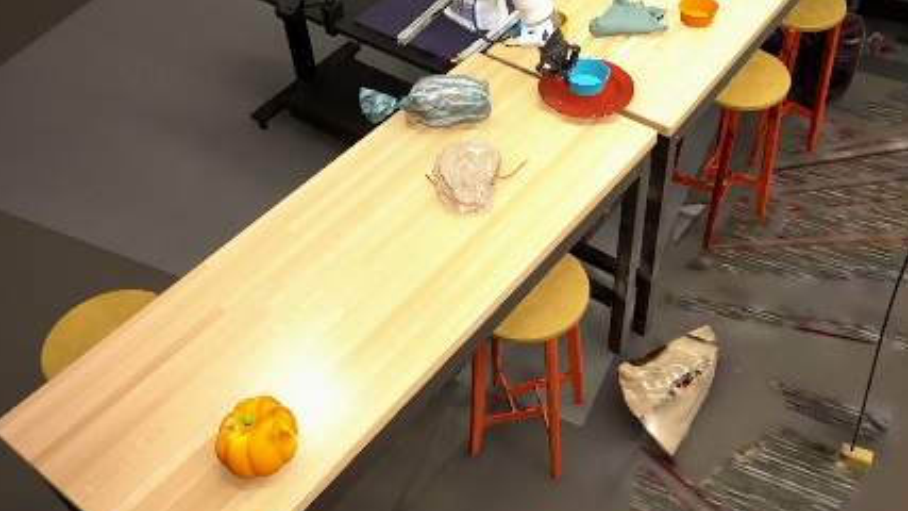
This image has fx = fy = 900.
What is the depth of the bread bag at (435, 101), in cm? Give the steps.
Actual size ≈ 32.9 cm
Edges: (363, 112), (488, 94)
Size in pixels = √((488 - 363)² + (112 - 94)²) = 126 px
Depth = focal length · actual size / size in pixels = 900 · 32.9 / 126 = 235.0 cm
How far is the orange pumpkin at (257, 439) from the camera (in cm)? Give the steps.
Actual size ≈ 13.6 cm
Edges: (229, 411), (282, 463)
Size in pixels = √((282 - 229)² + (463 - 411)²) = 74 px
Depth = focal length · actual size / size in pixels = 900 · 13.6 / 74 = 165.4 cm
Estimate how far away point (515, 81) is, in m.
2.492
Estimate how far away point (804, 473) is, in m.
2.714
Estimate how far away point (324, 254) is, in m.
2.058
